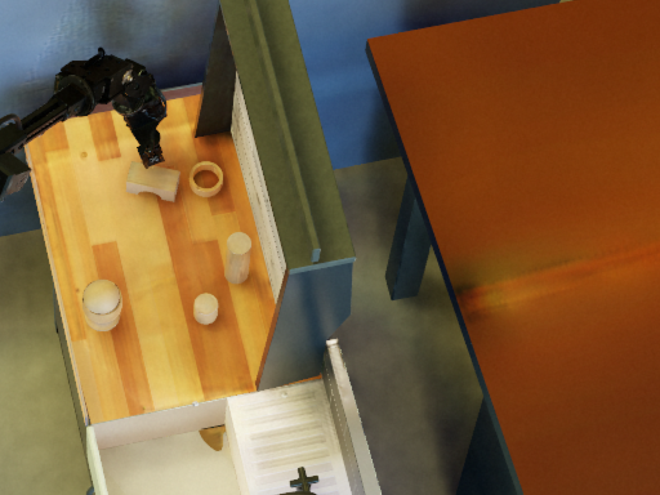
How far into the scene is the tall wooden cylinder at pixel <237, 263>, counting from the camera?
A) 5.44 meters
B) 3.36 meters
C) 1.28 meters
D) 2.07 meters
B) 3.36 meters

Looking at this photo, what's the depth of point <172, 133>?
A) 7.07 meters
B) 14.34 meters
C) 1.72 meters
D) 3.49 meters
D) 3.49 meters

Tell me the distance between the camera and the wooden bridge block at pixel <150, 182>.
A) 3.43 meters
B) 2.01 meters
A) 3.43 meters

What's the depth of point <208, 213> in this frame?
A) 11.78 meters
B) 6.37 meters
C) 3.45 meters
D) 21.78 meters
C) 3.45 meters

